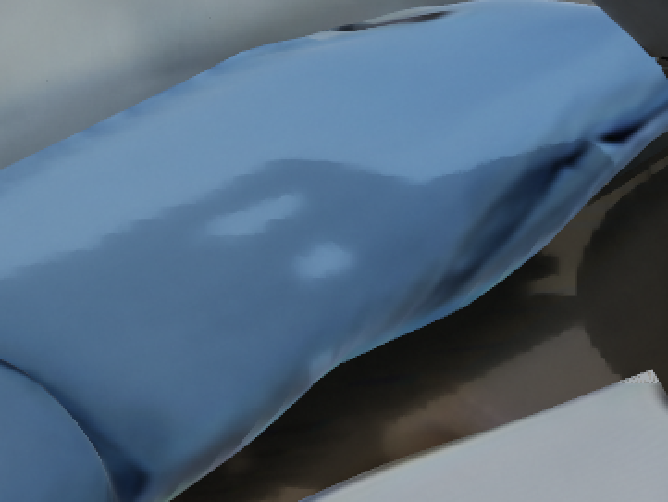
Query: Estimate the true distance between the spot at x=217, y=221 and the spot at x=456, y=39. Reply in plain English.
Result: My estimate is 97 mm.
Query: At what distance from the camera does the spot at x=480, y=221 appear? Reply in plain English.
Result: About 874 mm from the camera.
Query: Estimate the distance between the camera and the spot at x=217, y=221. Reply in plain English.
Result: 862 mm, roughly.
